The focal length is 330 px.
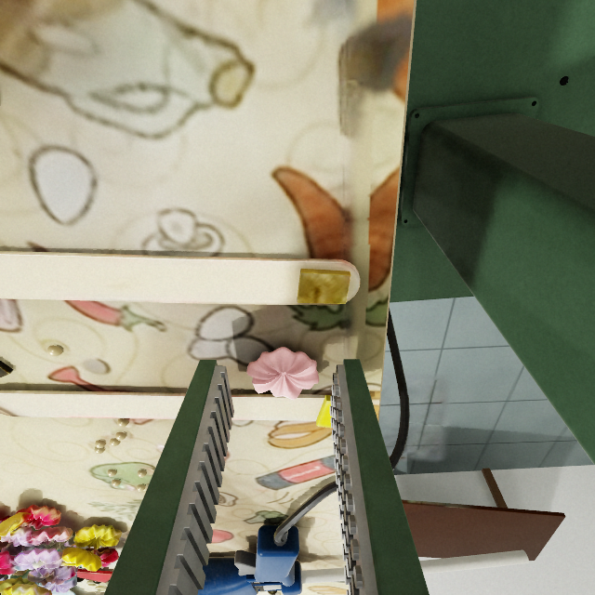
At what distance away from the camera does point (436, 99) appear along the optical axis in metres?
0.484

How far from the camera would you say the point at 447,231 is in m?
0.431

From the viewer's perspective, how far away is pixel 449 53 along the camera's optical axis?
1.481ft

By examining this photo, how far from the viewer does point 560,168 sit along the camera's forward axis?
0.289 meters

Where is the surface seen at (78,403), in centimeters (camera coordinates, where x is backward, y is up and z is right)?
(-12.3, -3.9, -8.0)

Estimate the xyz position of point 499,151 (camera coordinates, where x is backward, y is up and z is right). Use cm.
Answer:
(-34.5, 15.1, 20.8)

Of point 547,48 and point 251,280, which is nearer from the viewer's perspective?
point 251,280

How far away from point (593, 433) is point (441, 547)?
1525 mm

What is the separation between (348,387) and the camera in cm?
8.9

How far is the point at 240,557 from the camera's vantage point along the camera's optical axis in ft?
0.663

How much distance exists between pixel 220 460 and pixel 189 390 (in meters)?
0.021

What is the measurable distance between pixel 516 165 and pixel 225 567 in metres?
0.395

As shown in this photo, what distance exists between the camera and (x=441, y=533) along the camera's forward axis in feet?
4.207

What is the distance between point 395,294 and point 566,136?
0.380 m

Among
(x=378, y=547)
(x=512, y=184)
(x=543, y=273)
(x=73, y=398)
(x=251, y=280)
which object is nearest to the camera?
(x=378, y=547)

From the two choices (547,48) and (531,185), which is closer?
(531,185)

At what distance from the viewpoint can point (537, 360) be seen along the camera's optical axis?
0.271m
